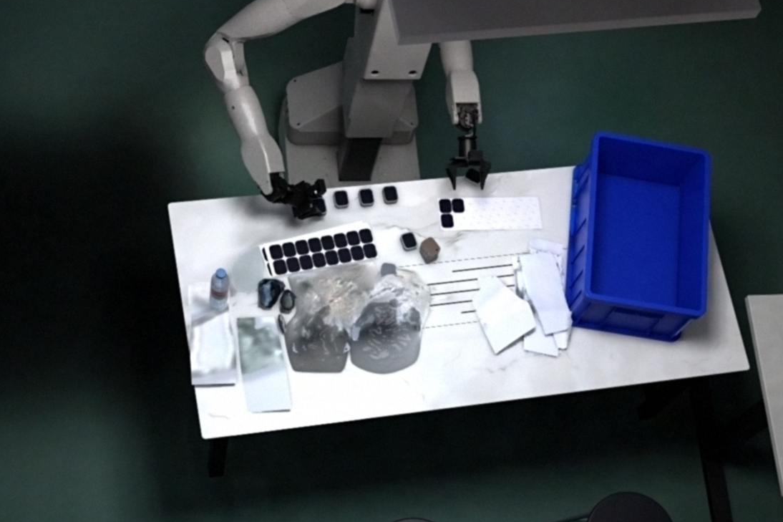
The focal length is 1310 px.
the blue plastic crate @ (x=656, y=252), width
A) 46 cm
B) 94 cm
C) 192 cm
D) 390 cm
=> A
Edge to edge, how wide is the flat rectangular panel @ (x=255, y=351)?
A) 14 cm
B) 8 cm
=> A
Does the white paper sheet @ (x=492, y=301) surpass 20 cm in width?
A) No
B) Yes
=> A
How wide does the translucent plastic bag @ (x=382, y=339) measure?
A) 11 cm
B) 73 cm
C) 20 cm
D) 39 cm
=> C
